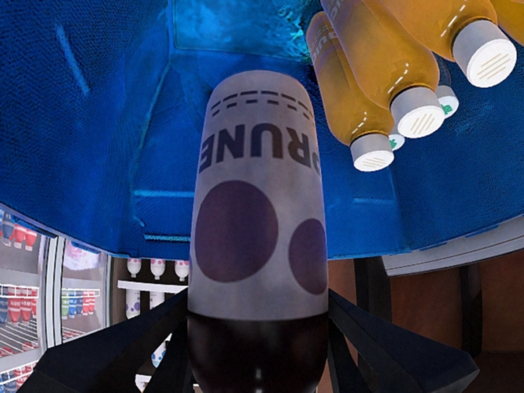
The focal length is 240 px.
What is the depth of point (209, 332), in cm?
7.6
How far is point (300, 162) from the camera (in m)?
0.100
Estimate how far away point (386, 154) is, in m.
0.192
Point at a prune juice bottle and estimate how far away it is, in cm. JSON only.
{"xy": [231, 287], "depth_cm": 7.9}
